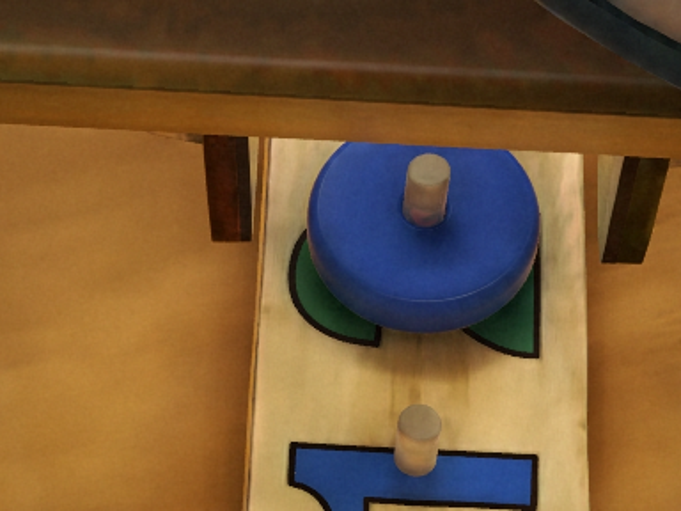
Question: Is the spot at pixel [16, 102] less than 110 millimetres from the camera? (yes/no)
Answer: no

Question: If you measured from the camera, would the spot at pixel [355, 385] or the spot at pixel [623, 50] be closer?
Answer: the spot at pixel [623, 50]

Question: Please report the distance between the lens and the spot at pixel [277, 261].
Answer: ~406 millimetres

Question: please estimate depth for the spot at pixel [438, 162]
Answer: ~391 millimetres

